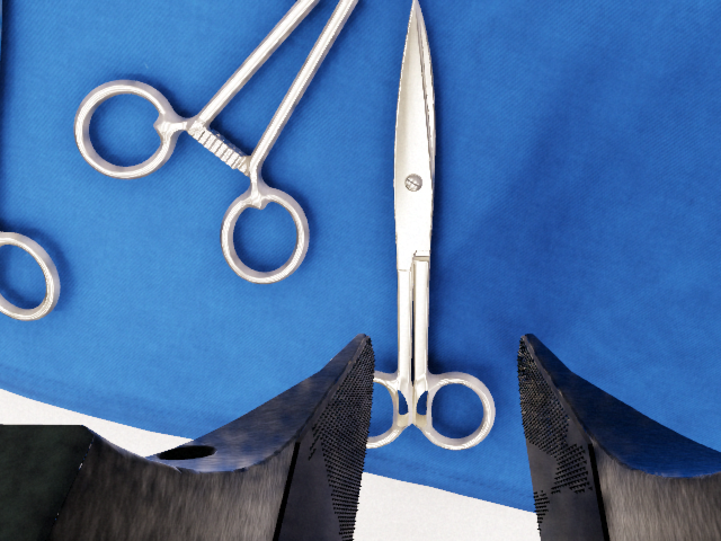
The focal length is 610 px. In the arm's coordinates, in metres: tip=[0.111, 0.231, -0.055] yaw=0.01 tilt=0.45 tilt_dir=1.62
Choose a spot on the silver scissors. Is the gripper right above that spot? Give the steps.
Silver scissors: pixel (409, 220)
Going straight down, the gripper lands at: (447, 260)
Gap right in the picture ≈ -0.011 m
Gap up in the picture ≈ 0.015 m
Picture right, in the arm's axes = (cos(yaw), sin(yaw)) = (cos(0.01), sin(0.01)) = (1.000, 0.010)
Picture up, in the arm's axes = (-sin(yaw), cos(yaw)) = (-0.010, 1.000)
Move = gap right × picture right + gap up × picture up = -0.011 × (1.000, 0.010) + 0.015 × (-0.010, 1.000) = (-0.011, 0.015) m
New position = tip + move = (0.111, 0.231) + (-0.011, 0.015) = (0.100, 0.246) m
Length of the move = √((-0.011)² + 0.015²) = 0.019 m
Lined up (within 0.02 m)? 0.019 < 0.02, so yes
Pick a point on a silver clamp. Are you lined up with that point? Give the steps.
Silver clamp: pixel (239, 160)
Going straight down, the gripper lands at: (447, 260)
Gap right in the picture ≈ -0.059 m
Gap up in the picture ≈ 0.033 m
Picture right, in the arm's axes = (cos(yaw), sin(yaw)) = (cos(0.01), sin(0.01)) = (1.000, 0.010)
Picture up, in the arm's axes = (-sin(yaw), cos(yaw)) = (-0.010, 1.000)
Move = gap right × picture right + gap up × picture up = -0.059 × (1.000, 0.010) + 0.033 × (-0.010, 1.000) = (-0.059, 0.032) m
New position = tip + move = (0.111, 0.231) + (-0.059, 0.032) = (0.052, 0.263) m
Length of the move = √((-0.059)² + 0.032²) = 0.067 m
Lined up (within 0.02 m)? 0.067 ≥ 0.02, so no
